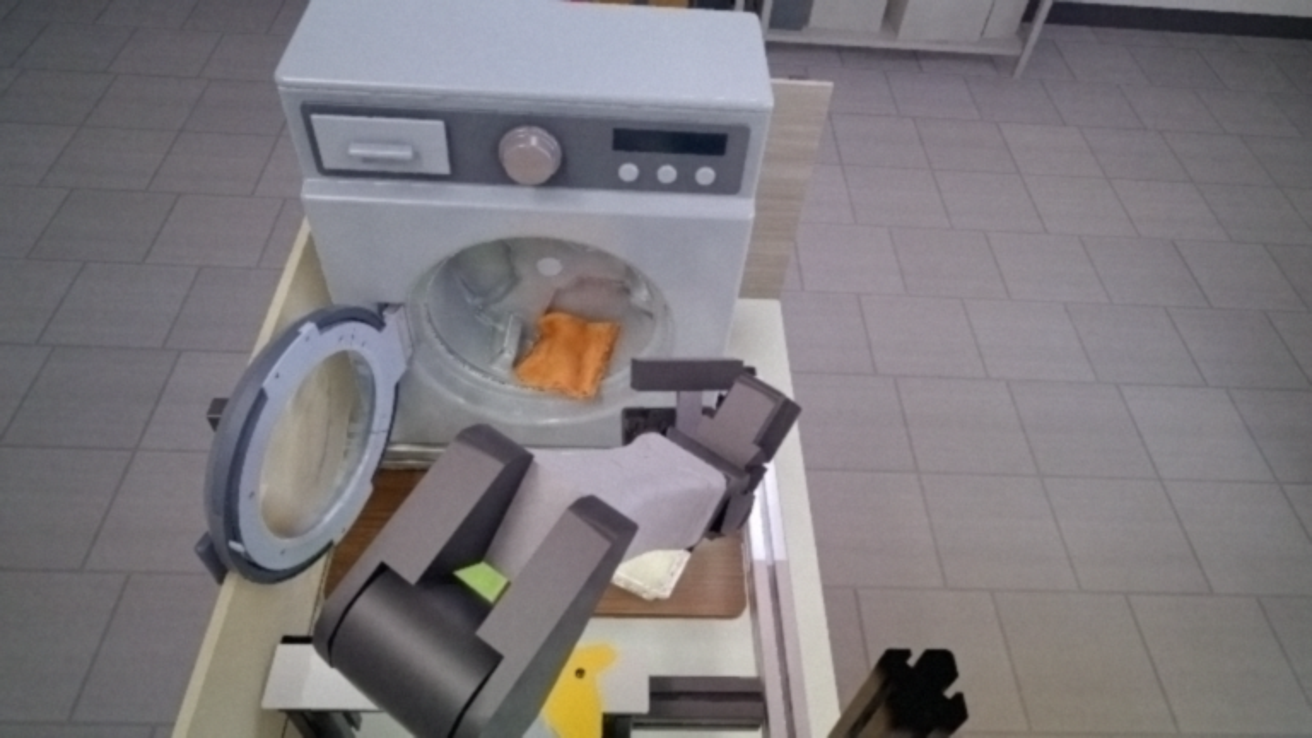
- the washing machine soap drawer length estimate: 0.100 meters.
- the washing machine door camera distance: 0.752 meters.
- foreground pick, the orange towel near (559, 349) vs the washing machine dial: The washing machine dial.
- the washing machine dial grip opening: 0.050 meters.
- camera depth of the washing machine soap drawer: 0.677 meters.
